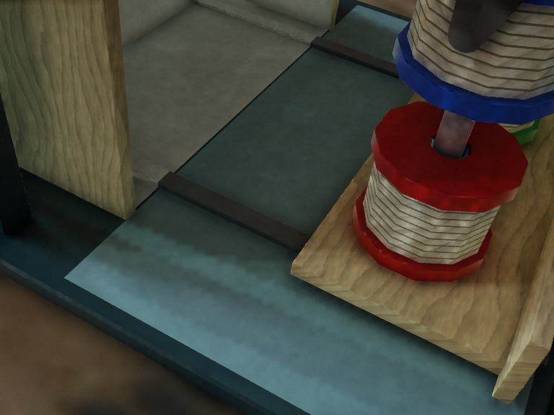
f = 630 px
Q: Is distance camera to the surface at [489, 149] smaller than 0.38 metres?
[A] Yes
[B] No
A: [A]
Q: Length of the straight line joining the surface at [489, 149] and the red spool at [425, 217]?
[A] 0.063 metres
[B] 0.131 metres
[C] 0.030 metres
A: [C]
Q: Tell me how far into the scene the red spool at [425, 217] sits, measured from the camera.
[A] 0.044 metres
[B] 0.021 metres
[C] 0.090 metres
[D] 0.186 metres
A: [D]
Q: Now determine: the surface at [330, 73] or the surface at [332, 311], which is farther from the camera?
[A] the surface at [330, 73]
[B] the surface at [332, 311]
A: [A]
